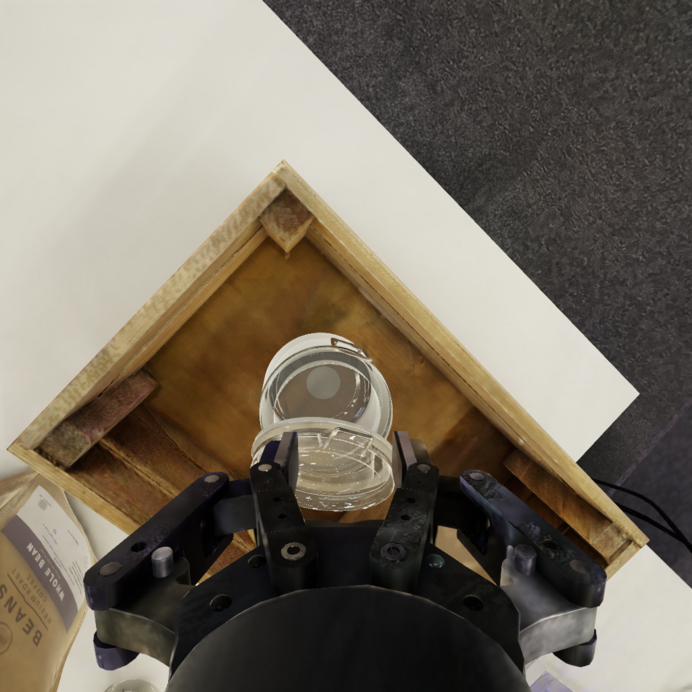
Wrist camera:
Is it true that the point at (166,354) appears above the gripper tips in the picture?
yep
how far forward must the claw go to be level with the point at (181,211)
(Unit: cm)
17.1 cm
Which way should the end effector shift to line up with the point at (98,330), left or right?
left
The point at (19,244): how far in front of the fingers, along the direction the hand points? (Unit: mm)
153 mm
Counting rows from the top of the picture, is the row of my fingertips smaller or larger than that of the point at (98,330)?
larger
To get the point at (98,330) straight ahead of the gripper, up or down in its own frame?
up
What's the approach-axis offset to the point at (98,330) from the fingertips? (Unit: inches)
6.2 in
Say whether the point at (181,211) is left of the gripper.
yep
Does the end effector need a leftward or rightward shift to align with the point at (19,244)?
left
